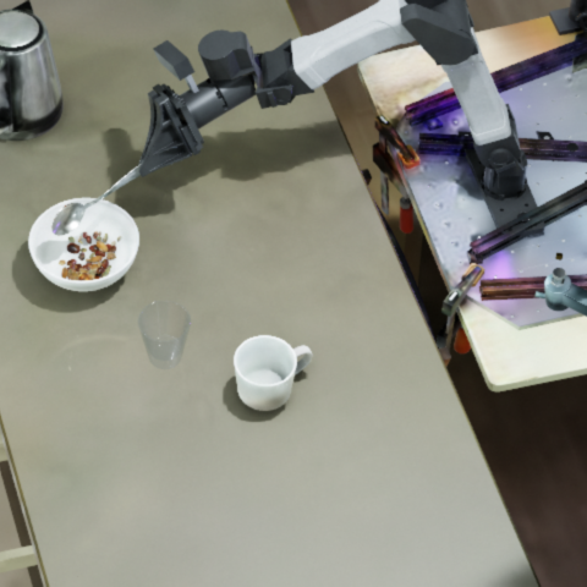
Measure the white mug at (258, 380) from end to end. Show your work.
Real span ≈ 10.5 cm
Edges: (245, 403), (282, 339)
Apparent span = sqrt((282 - 245)^2 + (403 - 339)^2) = 74 px
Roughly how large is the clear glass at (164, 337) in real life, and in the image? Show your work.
Real span ≈ 10.0 cm
Edges: (164, 300), (164, 369)
Apparent span = 369 - 300 = 69 px
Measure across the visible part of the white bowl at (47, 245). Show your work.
Real span ≈ 16.3 cm
Edges: (28, 244), (139, 244)
Apparent span = 139 - 28 = 111 px
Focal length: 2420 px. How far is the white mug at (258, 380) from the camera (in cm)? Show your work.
Distance = focal length * real span / apparent span = 2420 * 10.5 / 74 = 343.4 cm
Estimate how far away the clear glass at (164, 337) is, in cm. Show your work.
Distance = focal length * real span / apparent span = 2420 * 10.0 / 69 = 350.7 cm
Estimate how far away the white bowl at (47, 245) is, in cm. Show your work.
Distance = focal length * real span / apparent span = 2420 * 16.3 / 111 = 355.4 cm
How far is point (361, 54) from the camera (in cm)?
348.1
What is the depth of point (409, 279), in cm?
373.2
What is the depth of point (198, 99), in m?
3.529
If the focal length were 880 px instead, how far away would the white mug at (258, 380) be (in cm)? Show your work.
Distance = focal length * real span / apparent span = 880 * 10.5 / 74 = 124.9 cm
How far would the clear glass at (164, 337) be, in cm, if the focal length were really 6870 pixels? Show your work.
Distance = focal length * real span / apparent span = 6870 * 10.0 / 69 = 995.7 cm
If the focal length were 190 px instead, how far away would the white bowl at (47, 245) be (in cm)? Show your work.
Distance = focal length * real span / apparent span = 190 * 16.3 / 111 = 27.9 cm
